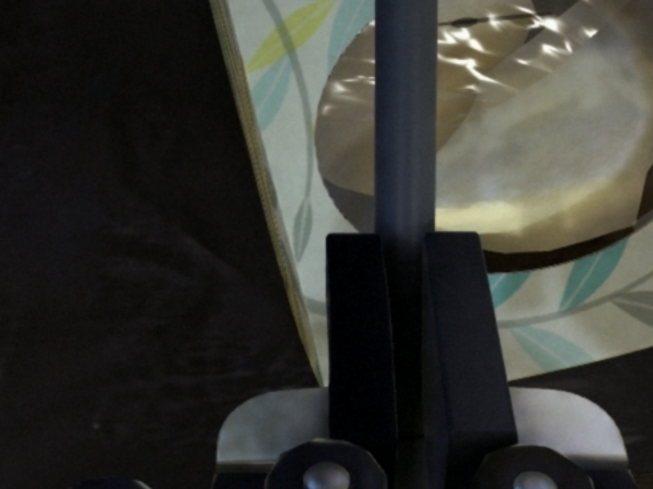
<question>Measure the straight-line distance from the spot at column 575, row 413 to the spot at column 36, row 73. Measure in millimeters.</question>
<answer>about 270 millimeters</answer>
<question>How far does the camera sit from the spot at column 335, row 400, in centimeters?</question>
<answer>about 11.0 centimeters</answer>
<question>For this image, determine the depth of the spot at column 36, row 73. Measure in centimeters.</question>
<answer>about 34.1 centimeters</answer>
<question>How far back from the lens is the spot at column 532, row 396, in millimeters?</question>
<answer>about 114 millimeters</answer>
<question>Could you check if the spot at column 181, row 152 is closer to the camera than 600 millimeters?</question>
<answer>yes</answer>
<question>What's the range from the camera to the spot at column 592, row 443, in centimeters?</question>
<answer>about 10.8 centimeters</answer>
